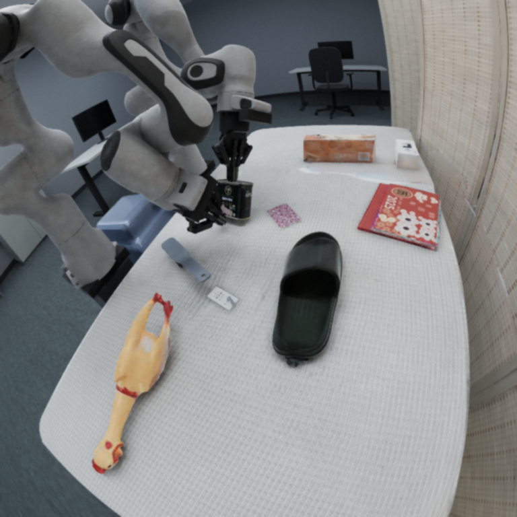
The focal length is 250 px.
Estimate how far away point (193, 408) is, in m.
0.345
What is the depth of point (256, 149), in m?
0.987
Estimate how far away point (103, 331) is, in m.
0.487
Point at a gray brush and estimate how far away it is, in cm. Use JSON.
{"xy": [173, 247], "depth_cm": 58.7}
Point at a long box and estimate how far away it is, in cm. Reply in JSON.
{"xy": [366, 149], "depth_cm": 71.2}
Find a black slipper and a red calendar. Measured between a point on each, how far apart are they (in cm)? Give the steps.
Black slipper: at (300, 278), depth ≈ 46.3 cm
Red calendar: at (415, 221), depth ≈ 50.3 cm
Offset in the image plane ≈ 30.9 cm
Depth offset = 50.3 - 46.3 = 4.0 cm
Straight-line distance = √(offset in the image plane² + depth offset²) = √(30.9² + 4.0²) = 31.2 cm
